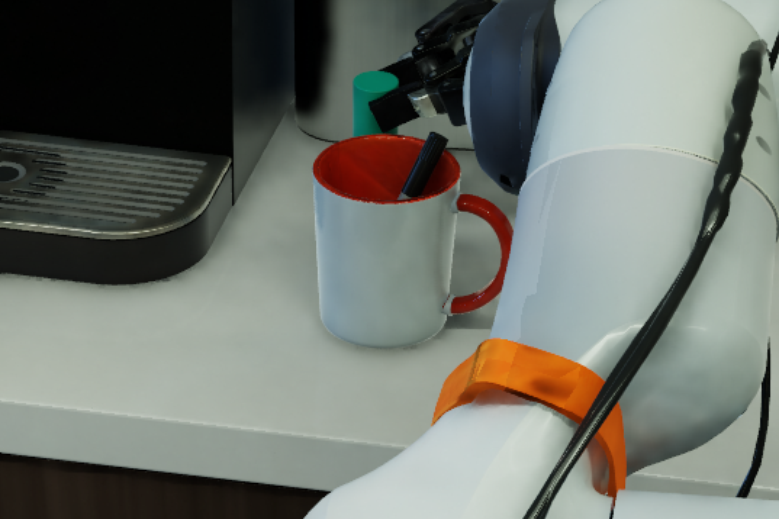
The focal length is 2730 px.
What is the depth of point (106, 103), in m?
1.818
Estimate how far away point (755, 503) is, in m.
1.041
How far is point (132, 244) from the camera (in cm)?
172.8
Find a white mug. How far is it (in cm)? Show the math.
Position in the image: (359, 260)
Edges: (409, 136), (420, 343)
Size in the image = √((420 - 409)² + (343 - 136)²) = 207 px
True size ≈ 13.0 cm
Depth = focal length × true size / size in the image = 2730 × 13.0 / 207 = 171.4 cm
